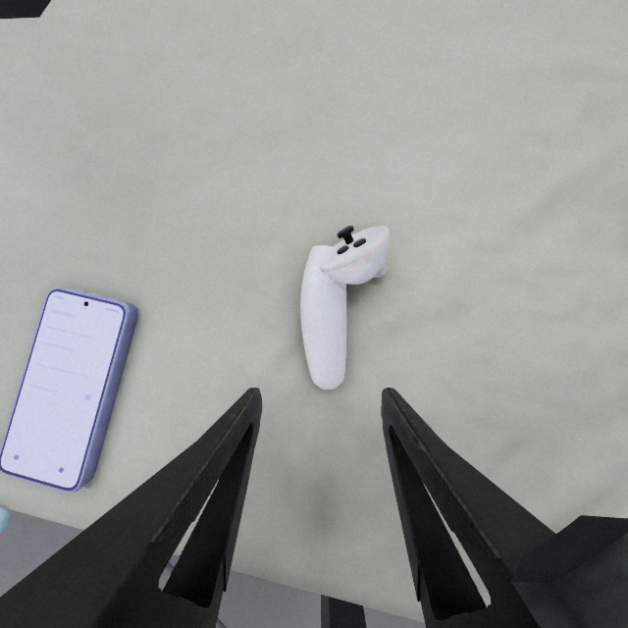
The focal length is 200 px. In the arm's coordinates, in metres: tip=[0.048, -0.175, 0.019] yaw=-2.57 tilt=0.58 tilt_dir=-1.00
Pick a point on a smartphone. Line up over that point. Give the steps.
Smartphone: pixel (65, 434)
Where the gripper would land: (320, 372)
Gap right in the image ≈ -0.211 m
Gap up in the image ≈ -0.056 m
Image right, in the arm's axes = (cos(yaw), sin(yaw)) = (cos(-2.57), sin(-2.57)) = (-0.841, -0.541)
Image up, in the arm's axes = (-sin(yaw), cos(yaw)) = (0.541, -0.841)
Move = gap right × image right + gap up × image up = -0.211 × (-0.841, -0.541) + (-0.056) × (0.541, -0.841) = (0.147, 0.161) m
New position = tip + move = (0.048, -0.175) + (0.147, 0.161) = (0.195, -0.014) m
Length of the move = √(0.147² + 0.161²) = 0.218 m
Lined up before the move (within 0.02 m)? 0.218 ≥ 0.02, so no
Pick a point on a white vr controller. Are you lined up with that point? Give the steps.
White vr controller: pixel (323, 301)
Where the gripper would land: (320, 372)
Gap right in the image ≈ 0.002 m
Gap up in the image ≈ 0.051 m
Image right, in the arm's axes = (cos(yaw), sin(yaw)) = (cos(-2.57), sin(-2.57)) = (-0.841, -0.541)
Image up, in the arm's axes = (-sin(yaw), cos(yaw)) = (0.541, -0.841)
Move = gap right × image right + gap up × image up = 0.002 × (-0.841, -0.541) + 0.051 × (0.541, -0.841) = (0.026, -0.044) m
New position = tip + move = (0.048, -0.175) + (0.026, -0.044) = (0.074, -0.219) m
Length of the move = √(0.026² + (-0.044)²) = 0.051 m
Lined up (within 0.02 m)? 0.051 ≥ 0.02, so no
